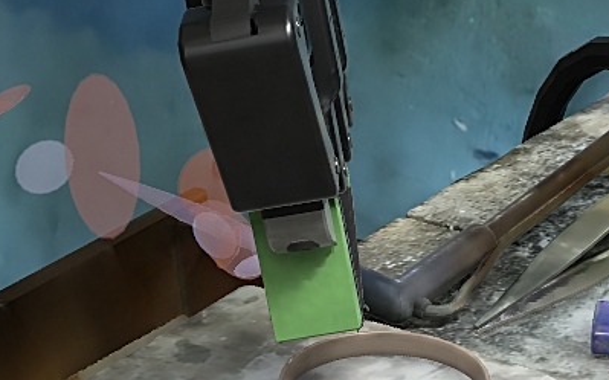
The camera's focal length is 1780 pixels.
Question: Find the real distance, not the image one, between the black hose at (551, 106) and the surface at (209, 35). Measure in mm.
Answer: 482 mm

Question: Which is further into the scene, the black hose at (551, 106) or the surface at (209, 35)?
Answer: The black hose at (551, 106)

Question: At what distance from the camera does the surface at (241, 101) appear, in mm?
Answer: 413 mm

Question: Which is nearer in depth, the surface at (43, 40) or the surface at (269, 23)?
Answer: The surface at (269, 23)

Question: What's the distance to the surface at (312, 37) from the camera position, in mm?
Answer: 448 mm

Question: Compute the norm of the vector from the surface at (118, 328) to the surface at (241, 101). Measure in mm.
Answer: 537 mm

